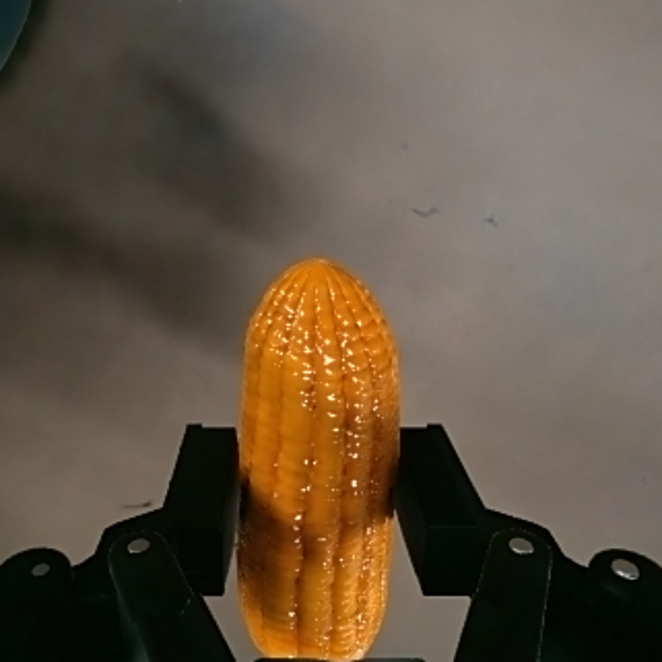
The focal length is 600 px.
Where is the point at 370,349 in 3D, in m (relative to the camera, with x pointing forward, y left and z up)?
(0.138, -0.009, -0.004)

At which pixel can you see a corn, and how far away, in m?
[298, 539], 0.155 m

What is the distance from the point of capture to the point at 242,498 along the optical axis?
0.166 metres

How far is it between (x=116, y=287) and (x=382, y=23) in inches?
7.55

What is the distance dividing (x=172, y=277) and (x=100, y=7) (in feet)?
0.445

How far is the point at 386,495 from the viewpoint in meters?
0.161

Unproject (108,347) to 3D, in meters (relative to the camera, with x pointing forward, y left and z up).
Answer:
(0.342, 0.130, -0.009)

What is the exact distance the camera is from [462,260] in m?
0.328

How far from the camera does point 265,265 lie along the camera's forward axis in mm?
322

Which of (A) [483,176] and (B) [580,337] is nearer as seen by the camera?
(A) [483,176]

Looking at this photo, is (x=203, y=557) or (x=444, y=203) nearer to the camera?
(x=203, y=557)

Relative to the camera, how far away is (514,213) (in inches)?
12.45

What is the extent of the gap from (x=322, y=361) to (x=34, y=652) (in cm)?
7.7

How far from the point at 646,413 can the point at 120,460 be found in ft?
1.073

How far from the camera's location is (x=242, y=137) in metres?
0.288

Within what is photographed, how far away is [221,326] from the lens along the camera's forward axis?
0.340 m

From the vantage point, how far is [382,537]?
0.549 feet

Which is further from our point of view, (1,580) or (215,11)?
(215,11)
